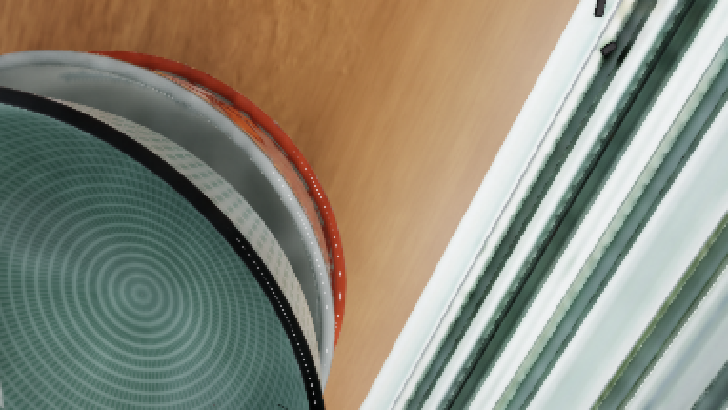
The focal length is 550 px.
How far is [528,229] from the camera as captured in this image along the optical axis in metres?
0.200

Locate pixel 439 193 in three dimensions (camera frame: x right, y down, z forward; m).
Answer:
(0.025, -0.004, 0.189)

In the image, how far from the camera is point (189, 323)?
134 mm

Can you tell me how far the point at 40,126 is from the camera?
101 mm

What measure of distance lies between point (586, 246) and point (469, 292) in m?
0.047

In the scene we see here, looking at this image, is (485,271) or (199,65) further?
(485,271)

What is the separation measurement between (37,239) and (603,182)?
16.8 centimetres

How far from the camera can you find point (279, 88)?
0.183m

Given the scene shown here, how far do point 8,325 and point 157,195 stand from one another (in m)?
0.057

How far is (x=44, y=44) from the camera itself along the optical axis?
0.182 metres

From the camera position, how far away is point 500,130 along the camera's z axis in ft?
0.602

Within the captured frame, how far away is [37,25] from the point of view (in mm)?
180

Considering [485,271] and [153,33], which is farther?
[485,271]

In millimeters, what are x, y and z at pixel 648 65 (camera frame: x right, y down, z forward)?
(91, -45, 186)

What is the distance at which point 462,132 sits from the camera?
0.184m

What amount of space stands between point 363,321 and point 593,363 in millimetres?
83

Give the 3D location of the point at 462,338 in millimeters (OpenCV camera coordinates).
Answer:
(37, 51, 211)

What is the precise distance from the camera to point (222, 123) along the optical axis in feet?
0.343

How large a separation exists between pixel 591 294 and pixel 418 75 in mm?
99

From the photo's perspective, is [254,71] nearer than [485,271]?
Yes

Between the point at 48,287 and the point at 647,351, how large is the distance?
0.199 meters
